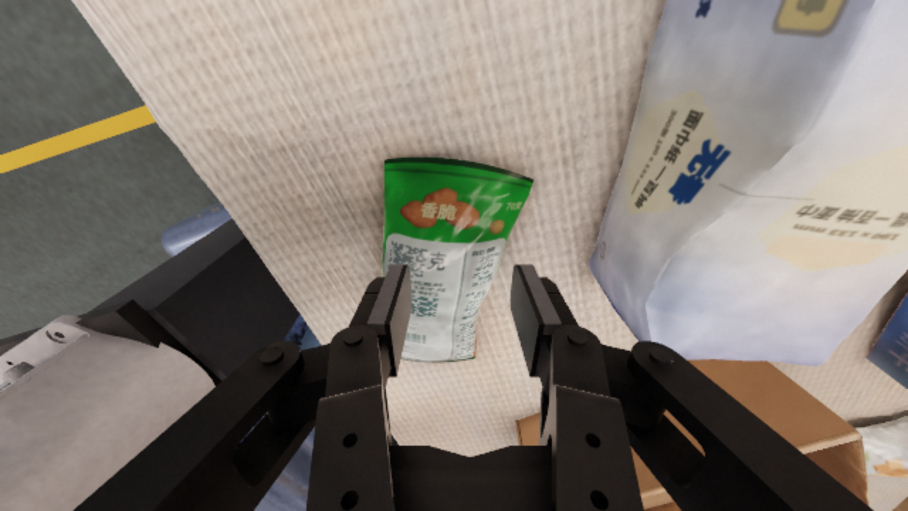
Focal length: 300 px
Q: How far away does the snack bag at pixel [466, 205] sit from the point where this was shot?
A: 209mm
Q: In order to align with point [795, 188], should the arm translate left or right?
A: Right
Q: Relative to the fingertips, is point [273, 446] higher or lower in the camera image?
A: Lower
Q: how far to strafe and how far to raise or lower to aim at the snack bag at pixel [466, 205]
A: 5mm right, 0mm up
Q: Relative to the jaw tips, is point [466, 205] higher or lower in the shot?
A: Higher
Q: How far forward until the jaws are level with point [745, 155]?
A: 38mm
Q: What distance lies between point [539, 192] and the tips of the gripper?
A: 140mm
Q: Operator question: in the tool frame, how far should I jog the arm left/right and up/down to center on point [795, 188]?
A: 138mm right, 34mm up
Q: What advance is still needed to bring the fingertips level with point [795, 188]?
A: 25mm
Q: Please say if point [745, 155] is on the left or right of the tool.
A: Right
